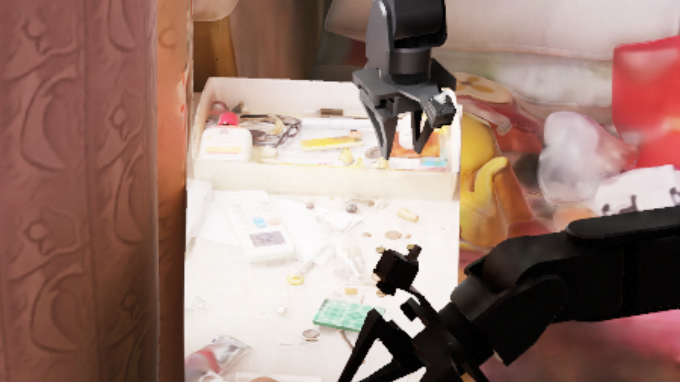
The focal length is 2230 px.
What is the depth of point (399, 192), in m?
2.587
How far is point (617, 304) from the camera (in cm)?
185.5
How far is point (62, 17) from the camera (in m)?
1.529
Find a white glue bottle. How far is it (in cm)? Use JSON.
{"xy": [241, 145], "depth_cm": 261.0}
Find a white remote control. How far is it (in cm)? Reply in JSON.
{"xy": [256, 207], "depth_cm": 253.4}
